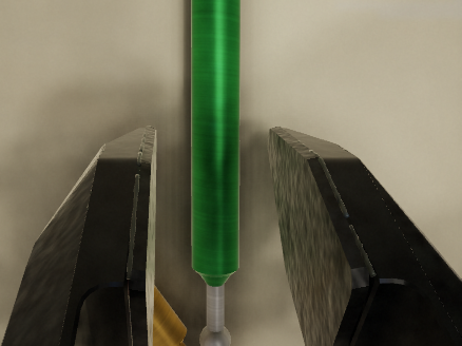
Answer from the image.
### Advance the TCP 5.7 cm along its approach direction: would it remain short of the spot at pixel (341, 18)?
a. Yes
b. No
b. No

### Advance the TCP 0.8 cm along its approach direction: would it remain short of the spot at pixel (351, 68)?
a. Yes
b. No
a. Yes

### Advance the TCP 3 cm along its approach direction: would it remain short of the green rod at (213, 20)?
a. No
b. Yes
a. No

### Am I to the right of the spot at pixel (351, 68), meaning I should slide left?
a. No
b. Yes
a. No

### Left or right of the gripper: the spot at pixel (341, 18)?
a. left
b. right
b. right

